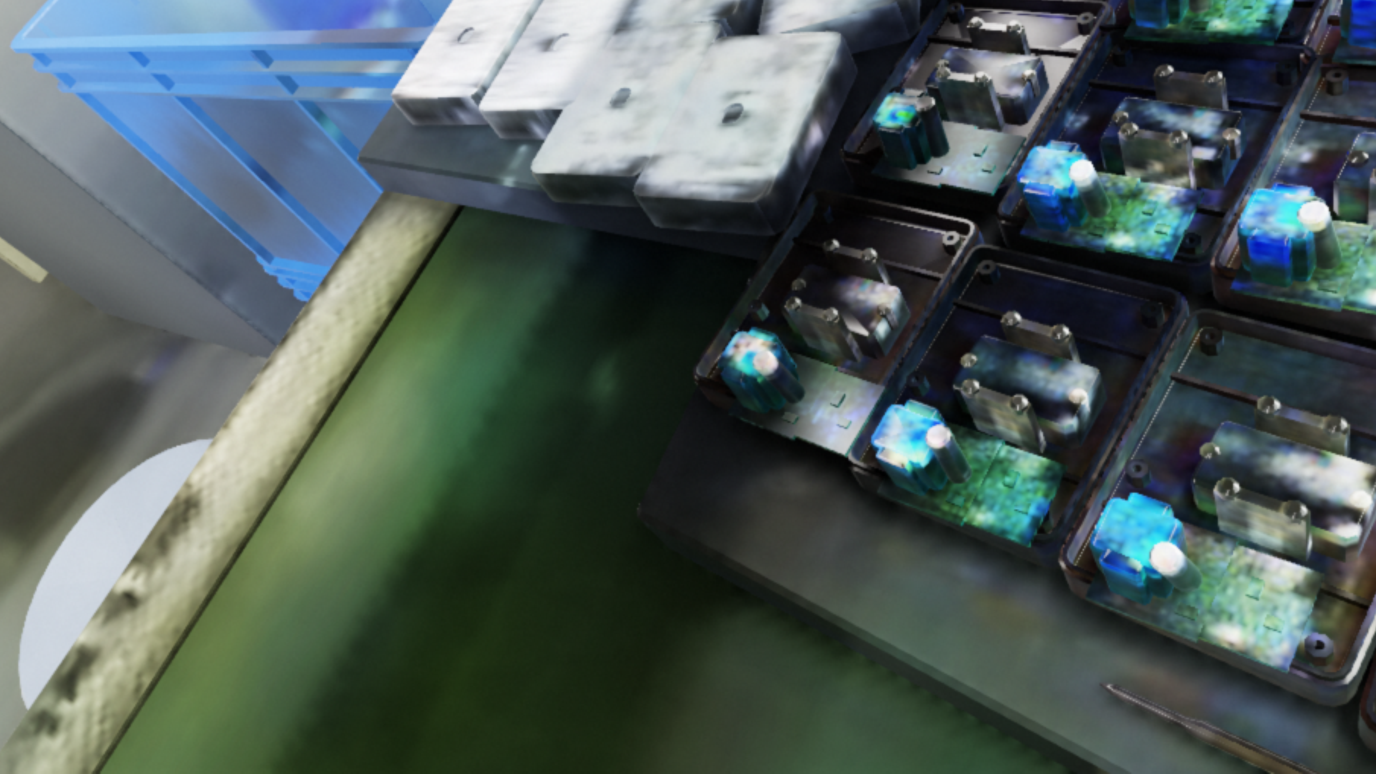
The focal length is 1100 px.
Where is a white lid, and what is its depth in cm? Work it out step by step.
Location: (732, 149)
Opposite edges: (699, 230), (790, 33)
Span in pixels = sqrt((790 - 699)^2 + (230 - 33)^2) = 217 px
True span: about 9.9 cm
Depth = focal length * true span / span in pixels = 1100 * 9.9 / 217 = 50.2 cm
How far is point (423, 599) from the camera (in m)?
0.468
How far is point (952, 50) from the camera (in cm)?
42.7
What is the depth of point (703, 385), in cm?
40.0
